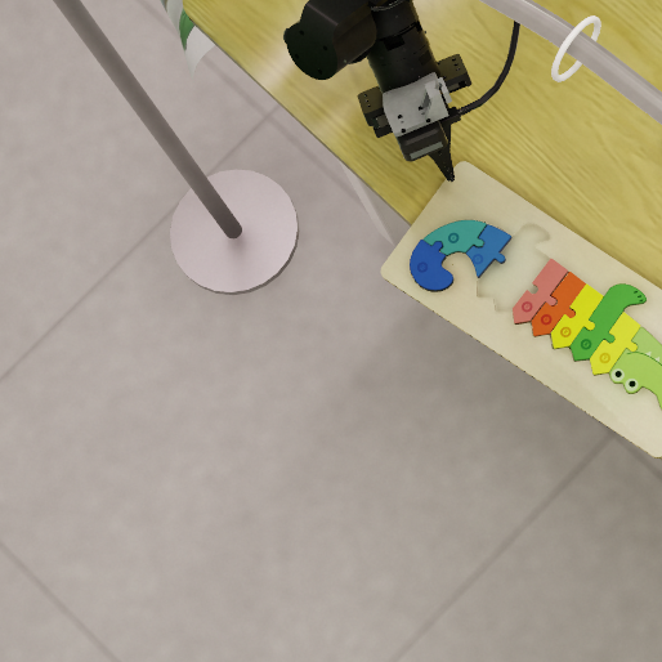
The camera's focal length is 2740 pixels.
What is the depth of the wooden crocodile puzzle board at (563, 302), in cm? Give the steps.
True size: about 13.5 cm
Edge pixels: (520, 368), (599, 248)
Apparent size = sqrt((599 - 520)^2 + (368 - 248)^2) = 144 px
Depth = focal length * true size / apparent size = 2740 * 13.5 / 144 = 256.9 cm
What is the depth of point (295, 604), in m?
3.257
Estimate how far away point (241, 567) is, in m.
3.275
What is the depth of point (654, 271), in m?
2.557
